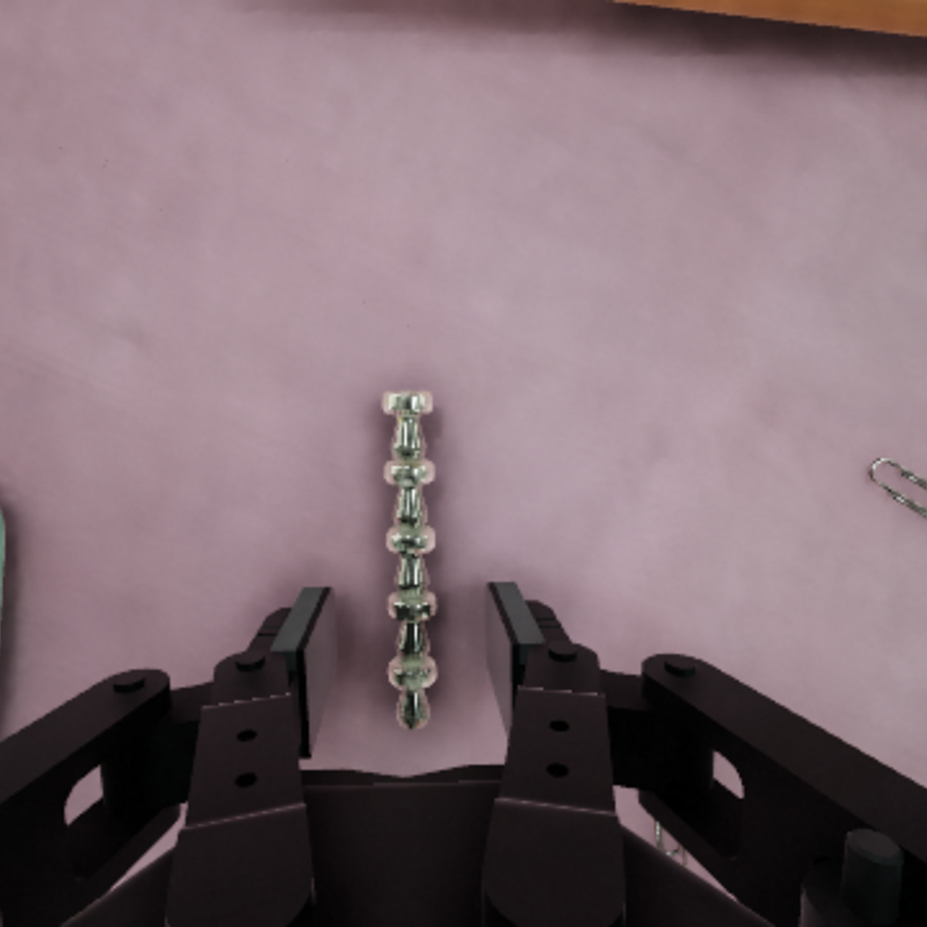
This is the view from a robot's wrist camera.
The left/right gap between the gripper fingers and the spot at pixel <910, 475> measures 12 centimetres right.
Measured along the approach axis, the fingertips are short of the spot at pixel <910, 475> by 1 centimetre.
